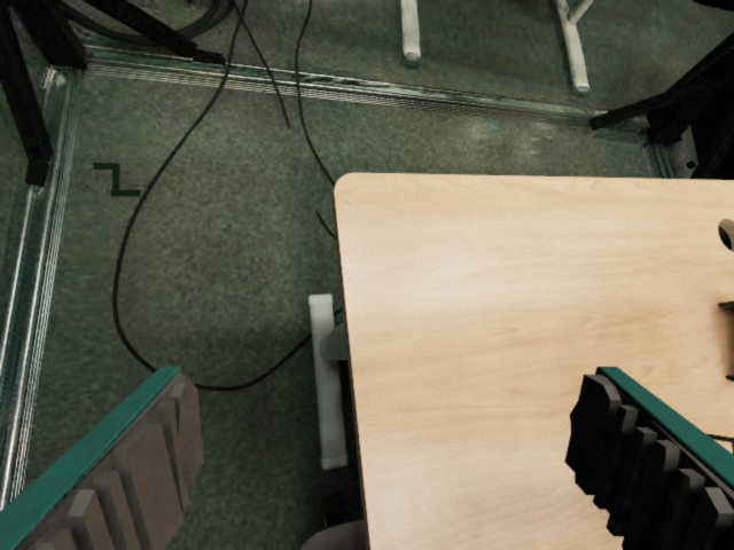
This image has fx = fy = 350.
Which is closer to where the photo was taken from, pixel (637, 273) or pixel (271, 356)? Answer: Pixel (637, 273)
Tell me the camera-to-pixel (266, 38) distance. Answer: 112.6 centimeters
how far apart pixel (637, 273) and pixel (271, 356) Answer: 77.4 centimeters
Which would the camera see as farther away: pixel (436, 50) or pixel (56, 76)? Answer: Pixel (436, 50)
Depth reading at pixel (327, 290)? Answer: 97.2 centimeters
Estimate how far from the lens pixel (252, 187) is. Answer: 99.2 centimeters
